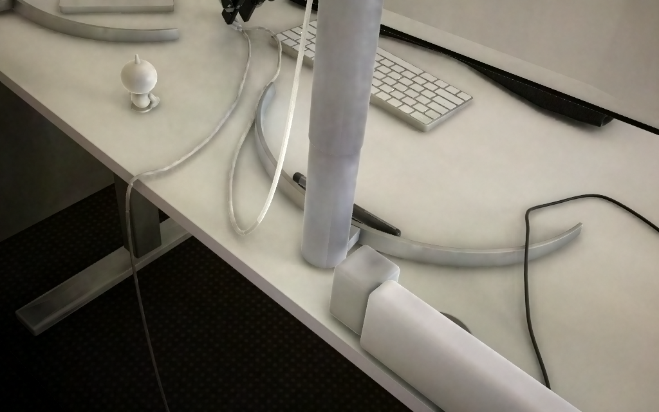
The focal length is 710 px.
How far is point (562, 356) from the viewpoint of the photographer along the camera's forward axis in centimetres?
65.0

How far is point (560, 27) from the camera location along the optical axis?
542 mm

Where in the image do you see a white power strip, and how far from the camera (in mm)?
(385, 304), 580 mm

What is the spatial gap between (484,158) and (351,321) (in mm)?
322

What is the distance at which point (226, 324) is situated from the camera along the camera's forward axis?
1737mm

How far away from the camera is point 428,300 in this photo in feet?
2.249

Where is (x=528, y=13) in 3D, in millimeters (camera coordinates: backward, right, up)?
(-550, 153, 148)

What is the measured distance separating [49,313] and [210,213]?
3.582 feet

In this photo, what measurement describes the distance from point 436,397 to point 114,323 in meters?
1.277

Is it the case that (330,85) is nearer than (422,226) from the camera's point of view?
Yes

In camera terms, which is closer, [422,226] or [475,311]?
[475,311]

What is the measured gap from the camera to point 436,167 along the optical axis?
0.840 metres

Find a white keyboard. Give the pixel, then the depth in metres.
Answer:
(392, 92), 0.931 metres

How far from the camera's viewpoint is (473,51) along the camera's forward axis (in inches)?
24.25

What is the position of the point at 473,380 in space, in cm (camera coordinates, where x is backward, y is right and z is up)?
(-54.3, 10.9, -13.2)

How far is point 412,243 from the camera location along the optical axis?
71.1cm

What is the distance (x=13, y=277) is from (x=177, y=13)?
103.0 centimetres

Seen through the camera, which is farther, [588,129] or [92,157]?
[92,157]

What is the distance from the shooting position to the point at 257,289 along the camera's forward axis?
1.827 m
